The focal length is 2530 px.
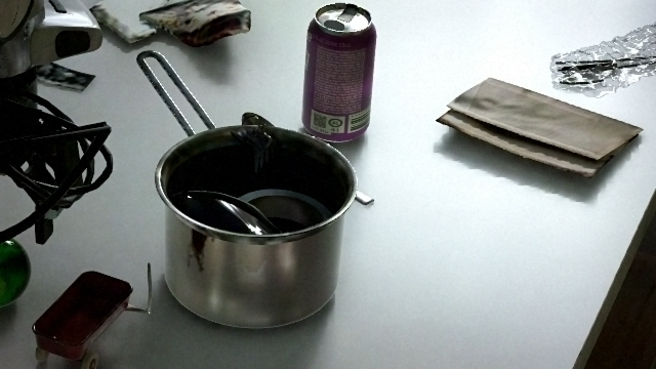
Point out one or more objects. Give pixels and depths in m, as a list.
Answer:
- purple can [339,28]: 2.348 m
- beige packet [548,126]: 2.420 m
- silver pot [214,257]: 2.108 m
- clear plastic bag [611,63]: 2.541 m
- red trolley [71,311]: 2.114 m

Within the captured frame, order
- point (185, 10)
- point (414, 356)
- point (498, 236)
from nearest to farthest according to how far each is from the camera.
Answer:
1. point (414, 356)
2. point (498, 236)
3. point (185, 10)

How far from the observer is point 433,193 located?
92.17 inches

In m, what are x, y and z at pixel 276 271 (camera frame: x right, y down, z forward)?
(-0.043, 0.072, 2.111)

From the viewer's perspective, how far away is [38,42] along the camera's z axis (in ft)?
6.548

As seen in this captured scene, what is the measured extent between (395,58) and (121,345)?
54.9 centimetres

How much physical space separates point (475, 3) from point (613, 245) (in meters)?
0.444

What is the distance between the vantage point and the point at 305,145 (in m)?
2.208

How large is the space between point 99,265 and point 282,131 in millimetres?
198

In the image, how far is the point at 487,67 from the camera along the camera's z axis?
253.7 centimetres

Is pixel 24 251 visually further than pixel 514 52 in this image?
No

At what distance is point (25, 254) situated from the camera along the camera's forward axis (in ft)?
7.053

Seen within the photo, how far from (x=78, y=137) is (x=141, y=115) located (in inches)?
38.98

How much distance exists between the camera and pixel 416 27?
2.596 metres

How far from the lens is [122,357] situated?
82.99 inches

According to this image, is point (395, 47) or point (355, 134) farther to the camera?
point (395, 47)

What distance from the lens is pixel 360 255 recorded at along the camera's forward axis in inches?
88.61

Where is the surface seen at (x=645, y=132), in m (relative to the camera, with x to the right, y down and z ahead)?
(0.307, -0.050, 2.451)
